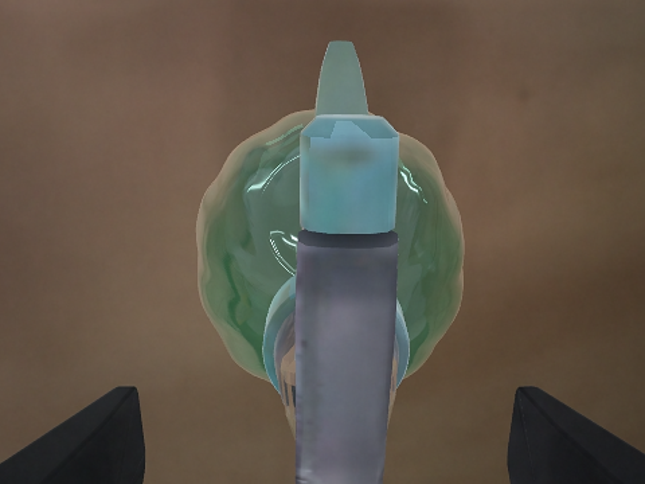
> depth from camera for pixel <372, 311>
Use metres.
0.108 m or so.
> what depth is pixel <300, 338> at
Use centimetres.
Looks like 11.0 cm.
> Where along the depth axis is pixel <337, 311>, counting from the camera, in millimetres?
108 mm from the camera.
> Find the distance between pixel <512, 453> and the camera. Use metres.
Roughly 0.115 m.
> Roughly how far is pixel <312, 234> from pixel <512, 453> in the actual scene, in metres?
Straight line: 0.044 m.
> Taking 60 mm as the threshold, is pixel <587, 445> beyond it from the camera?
Yes.
